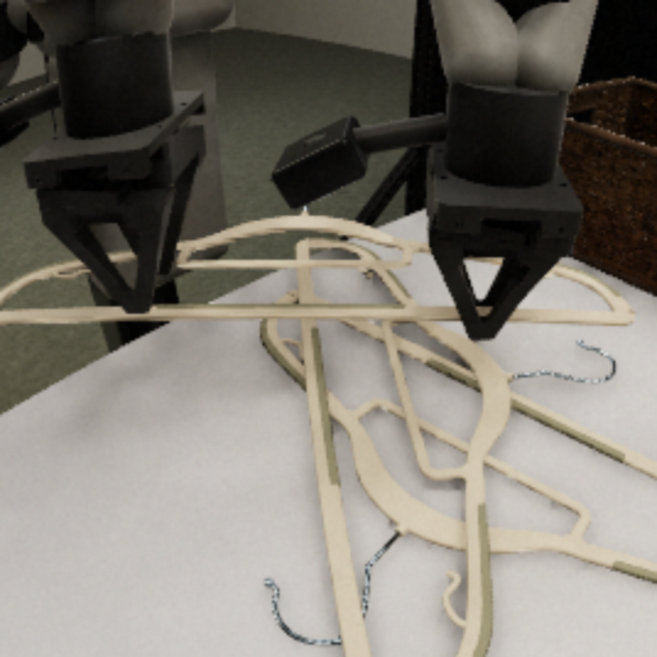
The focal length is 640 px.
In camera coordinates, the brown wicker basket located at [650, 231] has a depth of 46.7 cm.
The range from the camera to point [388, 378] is 42.2 cm.
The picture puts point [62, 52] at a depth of 26.6 cm.
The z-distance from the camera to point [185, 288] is 180.3 cm.
